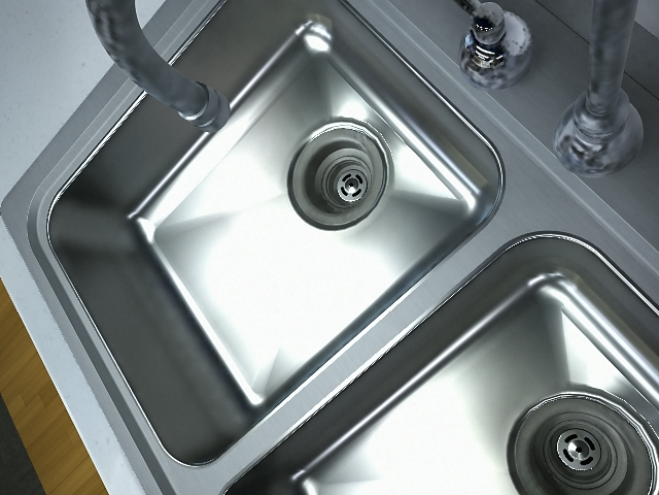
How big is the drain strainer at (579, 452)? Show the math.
Actual size ≈ 4.2 cm
Opposite edges: (579, 428), (579, 471)
Size in pixels = 471 - 428 = 43 px
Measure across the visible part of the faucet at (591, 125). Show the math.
Actual size ≈ 5.8 cm
Opposite edges: (570, 105), (629, 163)
Size in pixels = sqrt((629 - 570)^2 + (163 - 105)^2) = 83 px
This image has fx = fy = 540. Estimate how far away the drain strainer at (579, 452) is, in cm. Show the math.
Distance = focal length * actual size / size in pixels = 540 * 4.2 / 43 = 52.7 cm
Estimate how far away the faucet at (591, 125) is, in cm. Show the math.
Distance = focal length * actual size / size in pixels = 540 * 5.8 / 83 = 37.7 cm
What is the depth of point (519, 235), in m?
0.417
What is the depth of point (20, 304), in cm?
62.8
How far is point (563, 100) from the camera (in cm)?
40.7
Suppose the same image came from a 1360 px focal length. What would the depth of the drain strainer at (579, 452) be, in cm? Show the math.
Distance = focal length * actual size / size in pixels = 1360 * 4.2 / 43 = 132.8 cm
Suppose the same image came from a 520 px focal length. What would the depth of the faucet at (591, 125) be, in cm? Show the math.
Distance = focal length * actual size / size in pixels = 520 * 5.8 / 83 = 36.3 cm
